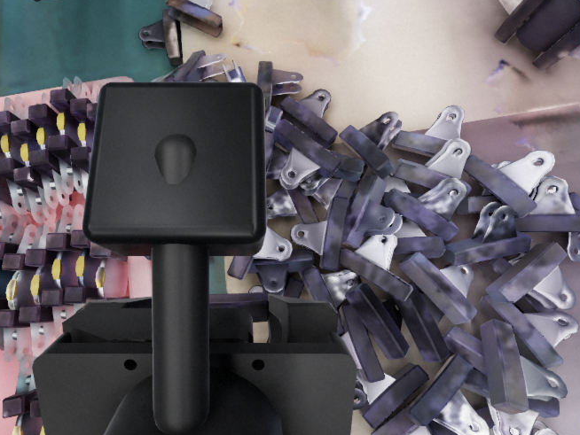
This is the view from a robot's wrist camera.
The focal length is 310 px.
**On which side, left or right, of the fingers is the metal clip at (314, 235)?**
Right.

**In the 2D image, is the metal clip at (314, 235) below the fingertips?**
No.

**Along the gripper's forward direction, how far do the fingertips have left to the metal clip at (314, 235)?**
62 millimeters.

